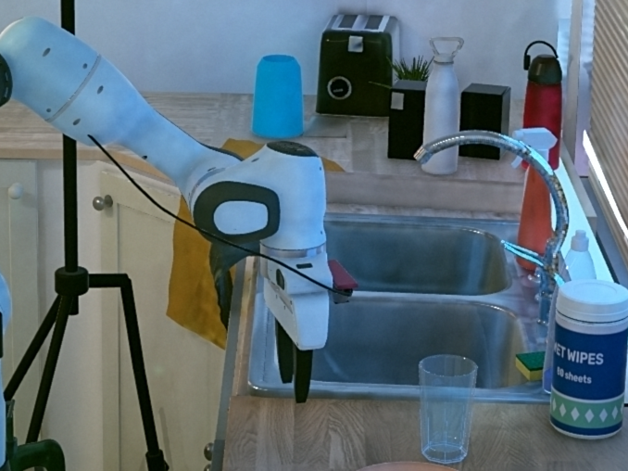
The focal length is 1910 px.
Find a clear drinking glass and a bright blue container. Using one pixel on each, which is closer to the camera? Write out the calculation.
Clear drinking glass: pixel (443, 386), depth ≈ 257.4 cm
Bright blue container: pixel (274, 83), depth ≈ 413.7 cm
Depths: 257.4 < 413.7
Closer to the camera: clear drinking glass
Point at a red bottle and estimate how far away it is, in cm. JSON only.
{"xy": [540, 90], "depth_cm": 392.2}
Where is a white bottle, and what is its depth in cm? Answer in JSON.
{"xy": [439, 94], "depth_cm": 388.8}
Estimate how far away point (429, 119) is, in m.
3.91
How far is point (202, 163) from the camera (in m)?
2.57
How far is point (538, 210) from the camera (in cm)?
332.7
